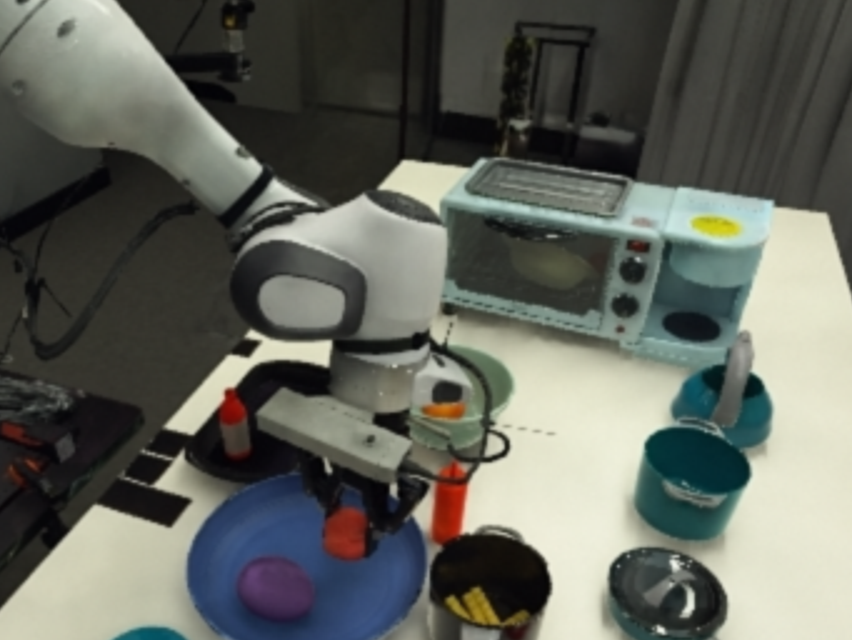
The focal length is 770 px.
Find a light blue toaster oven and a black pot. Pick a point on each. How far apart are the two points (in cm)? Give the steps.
Light blue toaster oven: at (508, 263), depth: about 115.6 cm
Black pot: at (513, 583), depth: about 78.6 cm
Difference across the image: about 39.0 cm
Depth difference = 115.6 - 78.6 = 37.0 cm
Straight-line distance = sqrt(difference across the image^2 + depth difference^2) = sqrt(39.0^2 + 37.0^2) = 53.8 cm
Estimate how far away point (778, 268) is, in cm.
139.5
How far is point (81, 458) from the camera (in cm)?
104.4
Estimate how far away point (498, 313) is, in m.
1.270
